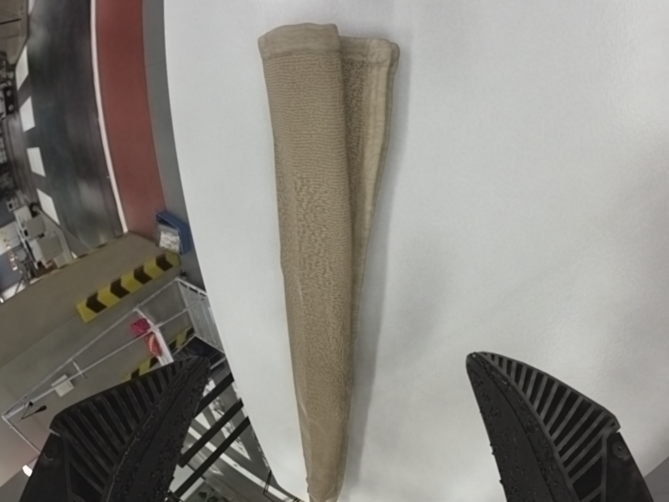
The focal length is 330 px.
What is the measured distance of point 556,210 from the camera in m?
0.164

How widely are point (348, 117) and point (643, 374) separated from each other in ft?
0.974

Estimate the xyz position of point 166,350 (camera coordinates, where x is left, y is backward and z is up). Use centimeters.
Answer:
(100.4, -171.5, -59.3)

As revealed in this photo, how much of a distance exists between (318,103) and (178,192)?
1.845m

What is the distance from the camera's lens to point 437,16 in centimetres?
14.9

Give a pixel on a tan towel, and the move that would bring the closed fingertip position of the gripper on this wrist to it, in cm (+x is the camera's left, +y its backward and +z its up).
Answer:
[339,86], offset (-0.2, -5.8, 11.9)

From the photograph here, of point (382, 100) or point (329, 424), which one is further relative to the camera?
point (329, 424)

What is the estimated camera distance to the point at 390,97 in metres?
0.183

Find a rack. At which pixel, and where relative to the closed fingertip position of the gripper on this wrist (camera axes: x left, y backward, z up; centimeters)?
[197,303], offset (82.2, -170.9, -28.9)

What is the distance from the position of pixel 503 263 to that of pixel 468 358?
0.411 ft

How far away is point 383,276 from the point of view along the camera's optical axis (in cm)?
25.2

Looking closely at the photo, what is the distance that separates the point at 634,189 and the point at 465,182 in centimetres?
11.0

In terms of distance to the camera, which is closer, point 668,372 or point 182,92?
point 668,372

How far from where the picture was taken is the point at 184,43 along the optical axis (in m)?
0.247

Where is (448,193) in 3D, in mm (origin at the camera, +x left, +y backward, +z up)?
(-72, -197, 36)

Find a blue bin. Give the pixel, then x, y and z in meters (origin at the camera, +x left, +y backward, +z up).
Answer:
[183,231], at (0.910, -1.823, 0.118)

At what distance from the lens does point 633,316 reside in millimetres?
155

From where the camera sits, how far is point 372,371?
309 mm

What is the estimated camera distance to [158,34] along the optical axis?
1.299 meters

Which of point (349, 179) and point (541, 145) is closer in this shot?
point (541, 145)
